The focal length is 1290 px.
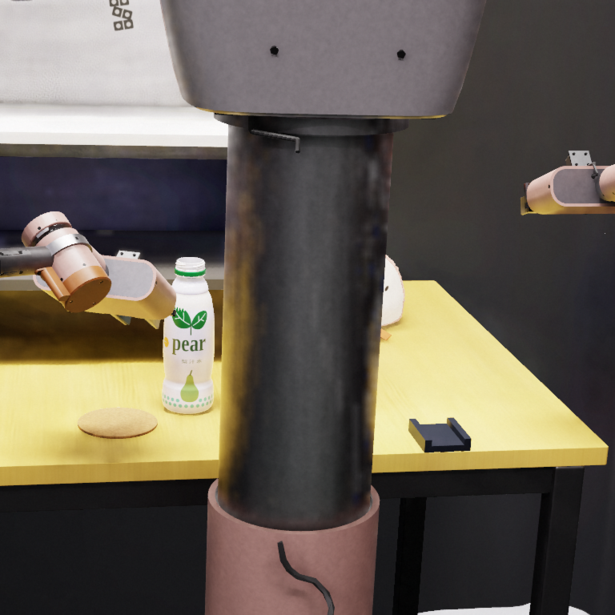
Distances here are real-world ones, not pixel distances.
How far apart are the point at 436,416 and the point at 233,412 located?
528 mm

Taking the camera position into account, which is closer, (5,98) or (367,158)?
(367,158)

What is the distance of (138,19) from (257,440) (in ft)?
3.254

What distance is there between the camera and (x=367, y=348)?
1.233 meters

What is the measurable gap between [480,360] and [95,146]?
2.287 feet

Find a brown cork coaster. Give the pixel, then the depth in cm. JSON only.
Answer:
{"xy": [129, 427], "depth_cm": 162.3}

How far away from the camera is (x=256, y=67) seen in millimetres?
1089

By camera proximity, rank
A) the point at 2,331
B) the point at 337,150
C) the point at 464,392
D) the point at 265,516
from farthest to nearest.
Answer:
the point at 2,331, the point at 464,392, the point at 265,516, the point at 337,150

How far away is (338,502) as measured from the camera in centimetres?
125.6

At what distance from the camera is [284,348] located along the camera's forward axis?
120.0 centimetres

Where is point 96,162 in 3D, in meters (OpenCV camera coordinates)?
(-0.337, -0.232, 2.058)

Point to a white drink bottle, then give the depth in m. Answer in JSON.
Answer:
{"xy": [180, 353], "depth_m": 1.656}

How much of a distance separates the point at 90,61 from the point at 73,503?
785 millimetres

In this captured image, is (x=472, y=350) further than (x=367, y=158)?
Yes

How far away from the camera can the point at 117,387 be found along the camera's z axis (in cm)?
177.1

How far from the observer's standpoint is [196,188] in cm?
209.8

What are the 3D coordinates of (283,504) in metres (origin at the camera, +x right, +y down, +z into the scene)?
(-0.023, 0.190, 1.243)

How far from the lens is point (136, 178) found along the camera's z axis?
207.6cm

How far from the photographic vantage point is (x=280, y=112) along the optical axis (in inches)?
43.45
